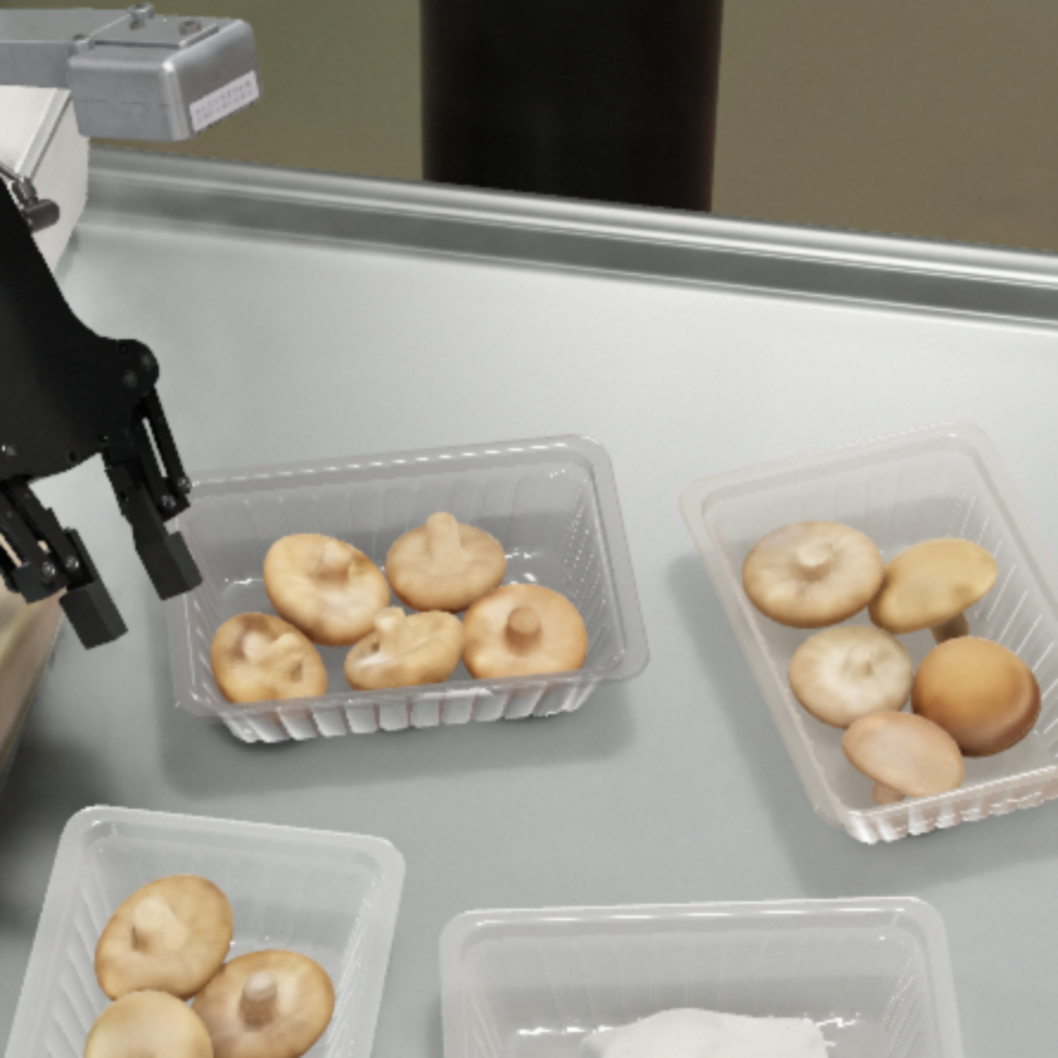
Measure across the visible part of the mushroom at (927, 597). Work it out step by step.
Physical size ~ 4.0 cm
Edge pixels: (910, 633), (957, 538)
Apparent size = sqrt((957 - 910)**2 + (633 - 538)**2) = 106 px
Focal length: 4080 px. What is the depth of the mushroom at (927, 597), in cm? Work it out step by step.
Distance from the camera = focal length * physical size / apparent size = 4080 * 4.0 / 106 = 154.0 cm
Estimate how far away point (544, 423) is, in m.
1.56
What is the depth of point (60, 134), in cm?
154.8
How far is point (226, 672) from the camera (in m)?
1.45
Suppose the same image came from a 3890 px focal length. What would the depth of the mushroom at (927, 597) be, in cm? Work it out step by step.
Distance from the camera = focal length * physical size / apparent size = 3890 * 4.0 / 106 = 146.8 cm
